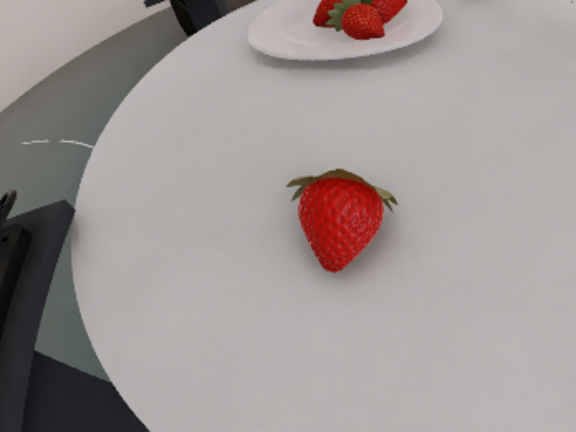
Q1. At what distance from the camera does the red strawberry at [338, 202] appear? In millimetres, please. Just the number.
A1. 136

Q2. how far behind point [27, 234], depth-wise, is point [110, 399]? In millimetres, please. Just the number.
A2. 42

Q3. quick check: point [2, 237] or point [134, 427] closer to cam?
A3. point [2, 237]

Q4. How far off is point [63, 398] from whoever took this picture? In millimetres, please. Just the number.
A4. 194

Q5. Check: point [47, 343] nearer than 600 millimeters to camera?
A5. No.

